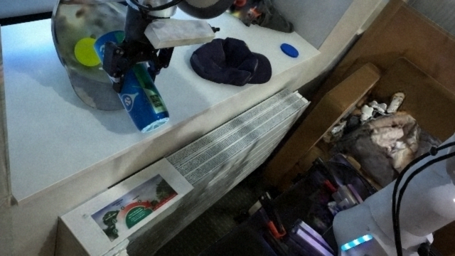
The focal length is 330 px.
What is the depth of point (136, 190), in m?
0.805
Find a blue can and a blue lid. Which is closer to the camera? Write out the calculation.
Blue can: pixel (137, 106), depth ≈ 62.6 cm
Blue lid: pixel (284, 46), depth ≈ 127.8 cm
Compare the depths: 62.6 < 127.8
Closer to the camera: blue can
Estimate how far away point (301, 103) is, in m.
1.389
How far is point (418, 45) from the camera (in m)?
1.702
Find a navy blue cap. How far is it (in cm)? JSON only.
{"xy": [242, 70], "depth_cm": 97.5}
